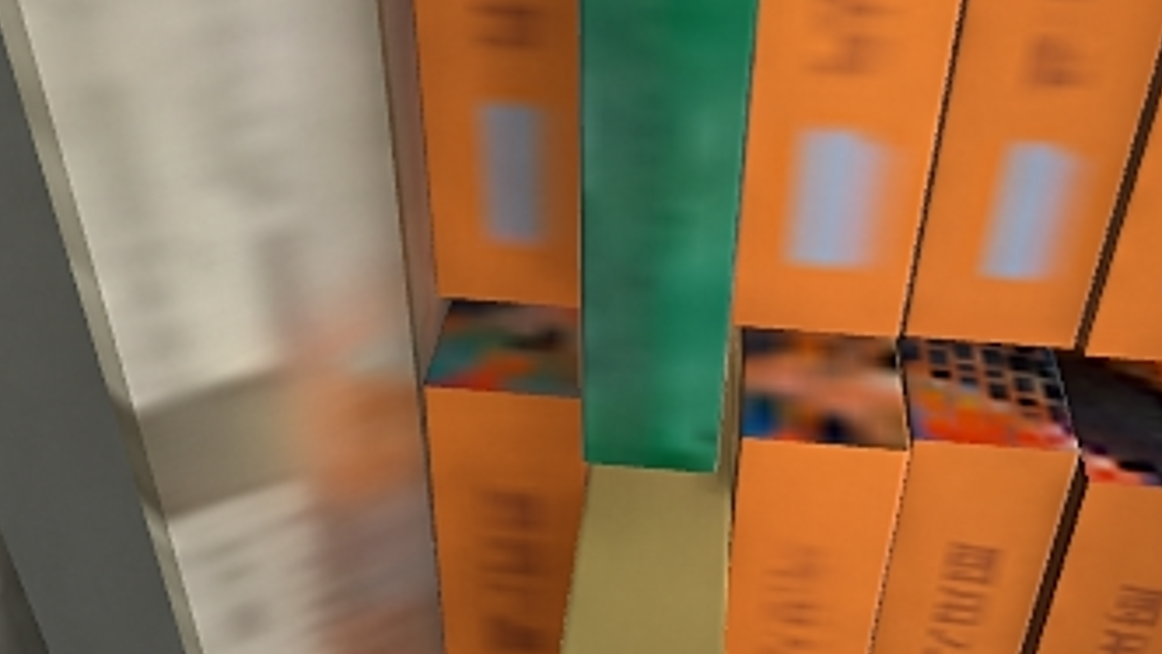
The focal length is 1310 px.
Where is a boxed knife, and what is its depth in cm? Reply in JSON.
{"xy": [663, 232], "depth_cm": 17.4}
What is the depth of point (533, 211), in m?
0.220
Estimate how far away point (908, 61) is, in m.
0.195
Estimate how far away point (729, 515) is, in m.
0.228
